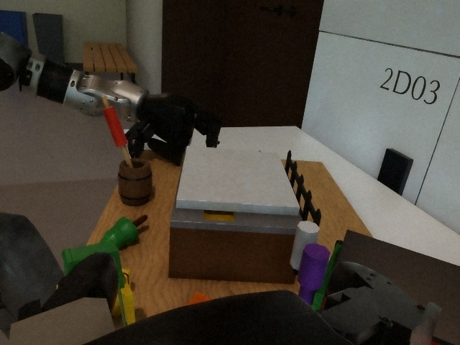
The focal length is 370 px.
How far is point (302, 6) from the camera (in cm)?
172.1
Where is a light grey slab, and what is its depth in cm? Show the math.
Position in the image: (215, 172)
Endpoints: (181, 176), (290, 183)
Span in the image = √((290 - 181)² + (183 - 176)²) = 109 px
True span ≈ 11.7 cm
Distance from the camera = focal length · true span / span in the image = 370 · 11.7 / 109 = 39.7 cm
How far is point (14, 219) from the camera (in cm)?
52.7
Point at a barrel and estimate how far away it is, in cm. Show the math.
Position in the image: (134, 187)
Endpoints: (134, 158), (134, 206)
Span in the image = 206 - 158 = 48 px
True span ≈ 6.2 cm
Distance from the camera = focal length · true span / span in the image = 370 · 6.2 / 48 = 47.8 cm
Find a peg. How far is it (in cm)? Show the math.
Position in the image: (318, 261)
Endpoints: (299, 270), (324, 277)
Span in the image = √((324 - 299)² + (277 - 270)²) = 26 px
True span ≈ 1.4 cm
Distance from the camera = focal length · true span / span in the image = 370 · 1.4 / 26 = 19.9 cm
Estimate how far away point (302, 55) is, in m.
1.75
